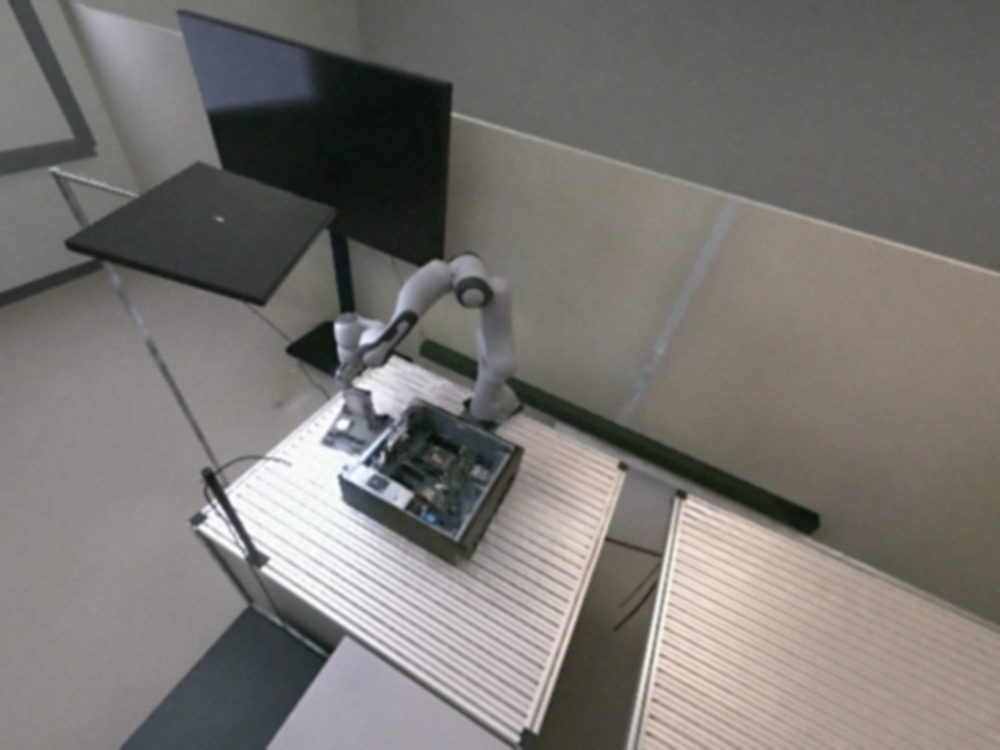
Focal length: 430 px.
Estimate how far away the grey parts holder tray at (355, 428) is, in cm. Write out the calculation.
Physical size ≈ 20.5 cm
Opposite edges: (345, 451), (373, 405)
Apparent size = √((373 − 345)² + (451 − 405)²) = 54 px
Depth = focal length × physical size ÷ apparent size = 430 × 20.5 ÷ 54 = 163.2 cm
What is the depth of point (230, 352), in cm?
303.2
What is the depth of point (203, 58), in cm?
211.3
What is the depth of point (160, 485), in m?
2.28
